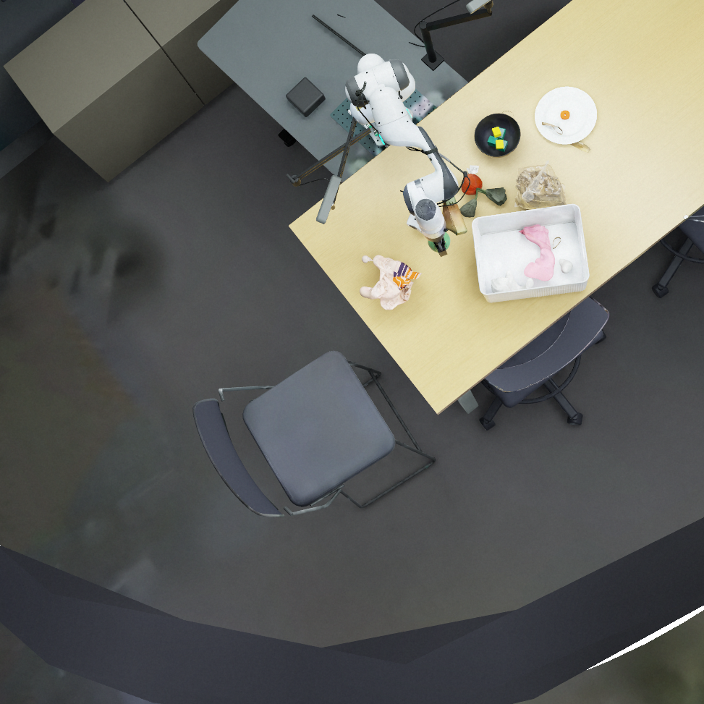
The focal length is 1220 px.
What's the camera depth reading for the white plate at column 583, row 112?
4.52 metres

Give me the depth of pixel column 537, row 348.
4.66 metres

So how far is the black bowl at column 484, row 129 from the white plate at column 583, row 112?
0.37 metres

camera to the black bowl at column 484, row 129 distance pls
4.55 metres

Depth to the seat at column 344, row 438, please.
4.66 metres

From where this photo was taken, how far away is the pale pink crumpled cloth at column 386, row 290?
4.40 metres

